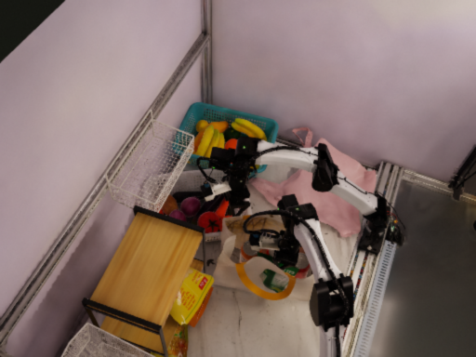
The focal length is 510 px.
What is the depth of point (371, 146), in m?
1.924
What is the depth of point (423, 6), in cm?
142.0
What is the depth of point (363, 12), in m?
1.498
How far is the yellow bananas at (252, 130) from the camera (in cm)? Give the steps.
True size ≈ 13.7 cm
Edge pixels: (234, 121), (266, 137)
Size in pixels = √((266 - 234)² + (137 - 121)²) = 36 px
Depth = focal length · true size / size in pixels = 510 · 13.7 / 36 = 194.1 cm
